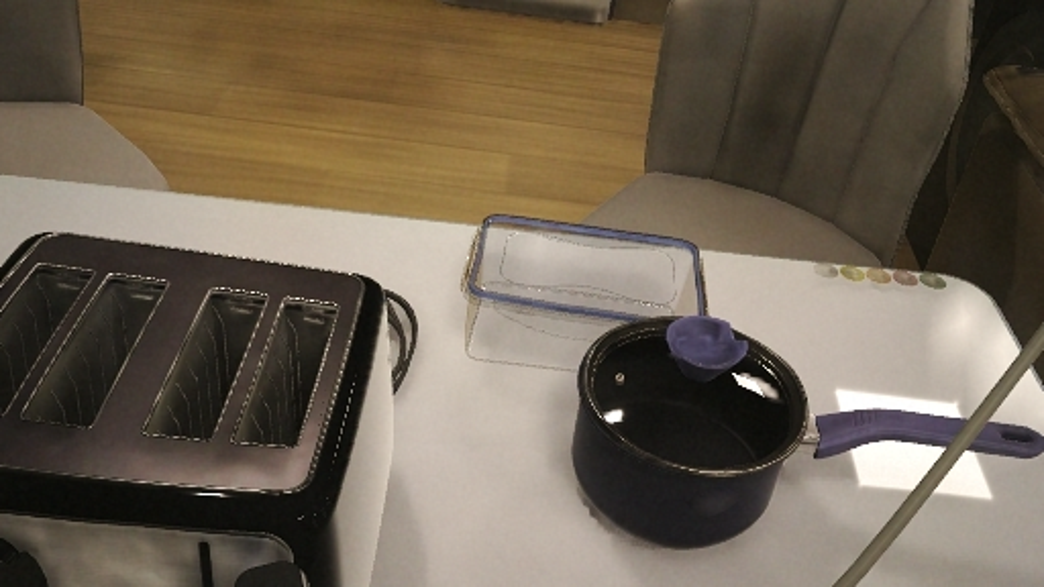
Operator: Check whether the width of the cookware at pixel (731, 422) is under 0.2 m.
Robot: Yes
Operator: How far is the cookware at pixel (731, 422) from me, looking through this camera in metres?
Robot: 0.73
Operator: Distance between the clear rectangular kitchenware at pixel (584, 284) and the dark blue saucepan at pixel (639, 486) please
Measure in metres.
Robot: 0.21
